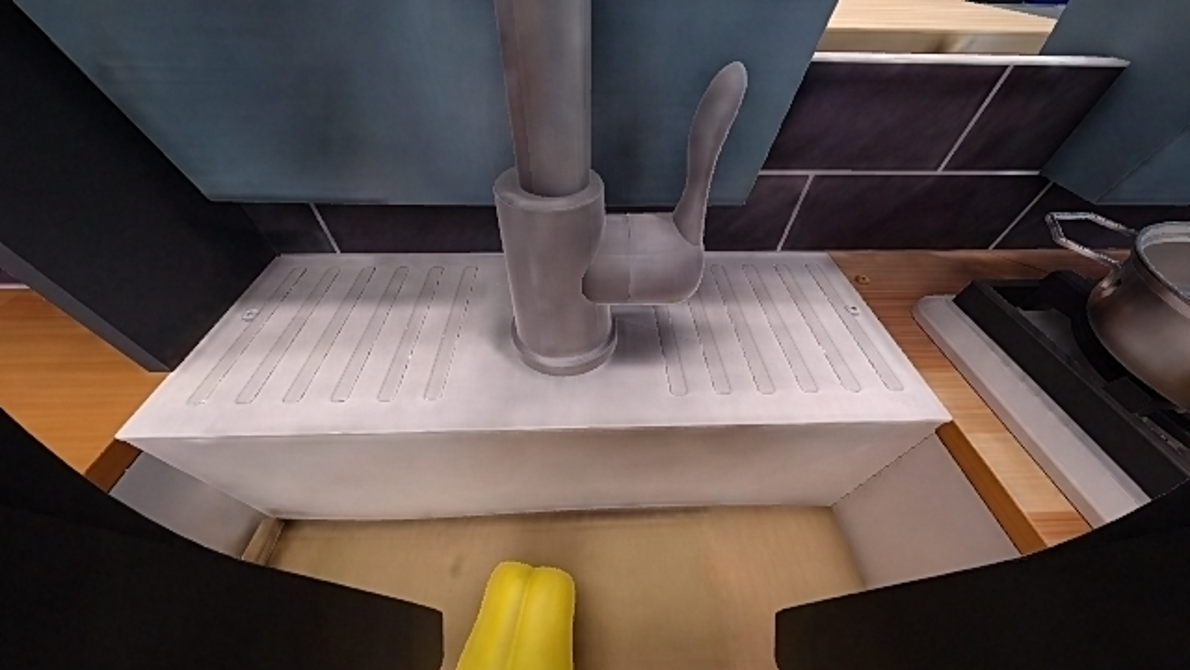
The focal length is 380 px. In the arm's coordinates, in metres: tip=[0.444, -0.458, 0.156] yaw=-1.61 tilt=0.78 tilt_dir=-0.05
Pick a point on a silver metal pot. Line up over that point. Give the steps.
Silver metal pot: pixel (1157, 313)
Going straight down, the gripper lands at: (597, 657)
Offset right in the picture ~ 0.171 m
Offset up in the picture ~ 0.077 m
Picture right, in the arm's axes = (cos(yaw), sin(yaw)) = (cos(-1.61), sin(-1.61)) = (-0.039, -0.999)
Picture up, in the arm's axes = (-sin(yaw), cos(yaw)) = (0.999, -0.039)
Move = offset right * picture right + offset up * picture up = 0.171 * (-0.039, -0.999) + 0.077 * (0.999, -0.039) = (0.070, -0.174) m
New position = tip + move = (0.444, -0.458) + (0.070, -0.174) = (0.514, -0.632) m
Length of the move = sqrt(0.070**2 + (-0.174)**2) = 0.188 m
Already lined up (within 0.02 m)? 0.188 >= 0.02, so no
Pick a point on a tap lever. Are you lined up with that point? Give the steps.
Tap lever: pixel (664, 239)
Going straight down, the gripper lands at: (597, 657)
Offset right in the picture ~ 0.020 m
Offset up in the picture ~ 0.106 m
Picture right, in the arm's axes = (cos(yaw), sin(yaw)) = (cos(-1.61), sin(-1.61)) = (-0.039, -0.999)
Picture up, in the arm's axes = (-sin(yaw), cos(yaw)) = (0.999, -0.039)
Move = offset right * picture right + offset up * picture up = 0.020 * (-0.039, -0.999) + 0.106 * (0.999, -0.039) = (0.105, -0.024) m
New position = tip + move = (0.444, -0.458) + (0.105, -0.024) = (0.549, -0.482) m
Length of the move = sqrt(0.105**2 + (-0.024)**2) = 0.108 m
Lined up (within 0.02 m)? 0.108 >= 0.02, so no
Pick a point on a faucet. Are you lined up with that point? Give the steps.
Faucet: pixel (547, 120)
Going straight down, the gripper lands at: (597, 657)
Offset right in the picture ~ -0.018 m
Offset up in the picture ~ 0.104 m
Picture right, in the arm's axes = (cos(yaw), sin(yaw)) = (cos(-1.61), sin(-1.61)) = (-0.039, -0.999)
Picture up, in the arm's axes = (-sin(yaw), cos(yaw)) = (0.999, -0.039)
Move = offset right * picture right + offset up * picture up = -0.018 * (-0.039, -0.999) + 0.104 * (0.999, -0.039) = (0.105, 0.014) m
New position = tip + move = (0.444, -0.458) + (0.105, 0.014) = (0.549, -0.444) m
Length of the move = sqrt(0.105**2 + 0.014**2) = 0.106 m
Lined up (within 0.02 m)? 0.106 >= 0.02, so no
